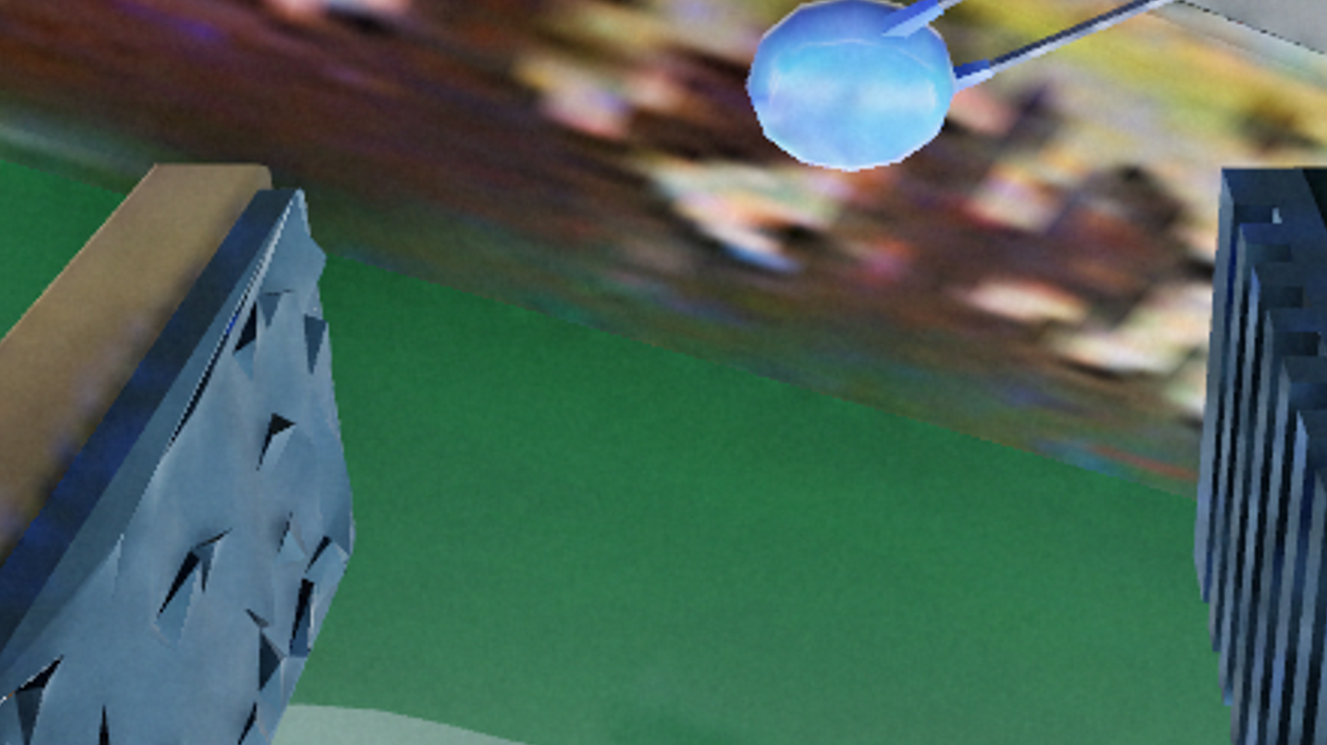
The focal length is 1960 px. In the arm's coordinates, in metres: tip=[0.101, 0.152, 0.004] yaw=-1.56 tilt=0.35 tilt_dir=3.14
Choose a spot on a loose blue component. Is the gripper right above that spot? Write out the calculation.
Loose blue component: pixel (851, 58)
Where the gripper would land: (800, 84)
Offset right in the picture ≈ 0.003 m
Offset up in the picture ≈ 0.002 m
Picture right, in the arm's axes = (cos(yaw), sin(yaw)) = (cos(-1.56), sin(-1.56)) = (0.011, -1.000)
Picture up, in the arm's axes = (-sin(yaw), cos(yaw)) = (1.000, 0.011)
Move = offset right · picture right + offset up · picture up = 0.003 · (0.011, -1.000) + 0.002 · (1.000, 0.011) = (0.002, -0.003) m
Target = tip + move = (0.101, 0.152) + (0.002, -0.003) = (0.103, 0.149) m
Distance to move = √(0.002² + (-0.003)²) = 0.004 m
Lined up (within 0.02 m)? 0.004 < 0.02, so yes
